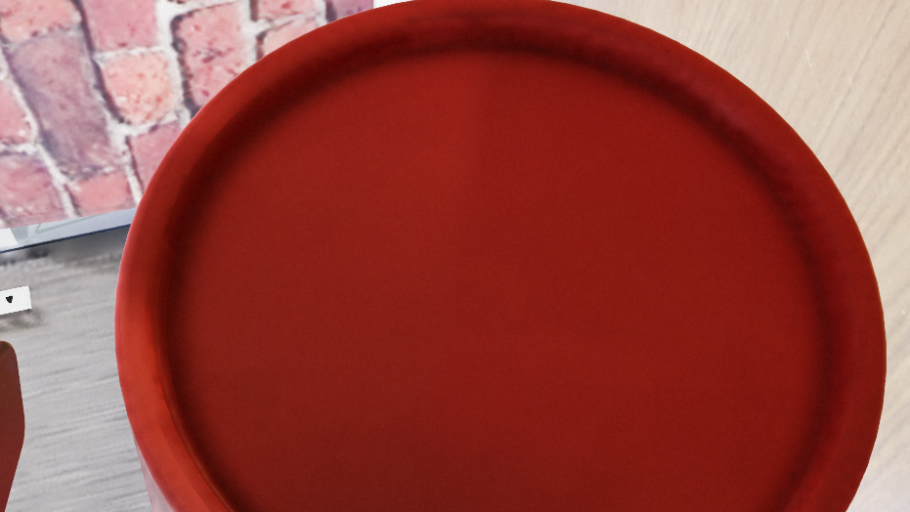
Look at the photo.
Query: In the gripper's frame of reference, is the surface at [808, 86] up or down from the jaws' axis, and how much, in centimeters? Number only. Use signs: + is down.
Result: 5.6
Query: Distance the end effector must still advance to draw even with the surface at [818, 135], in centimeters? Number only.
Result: 32.8
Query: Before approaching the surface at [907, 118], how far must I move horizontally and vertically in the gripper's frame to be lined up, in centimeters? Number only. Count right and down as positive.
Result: (17.1, 5.2)
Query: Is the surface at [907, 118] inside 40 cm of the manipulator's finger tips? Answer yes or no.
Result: yes
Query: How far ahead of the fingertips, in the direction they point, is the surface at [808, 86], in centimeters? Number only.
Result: 33.5
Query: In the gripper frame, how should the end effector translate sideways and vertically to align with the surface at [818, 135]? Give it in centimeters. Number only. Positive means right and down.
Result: (16.3, 7.3)
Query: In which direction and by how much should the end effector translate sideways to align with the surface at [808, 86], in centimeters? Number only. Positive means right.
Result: 15.9
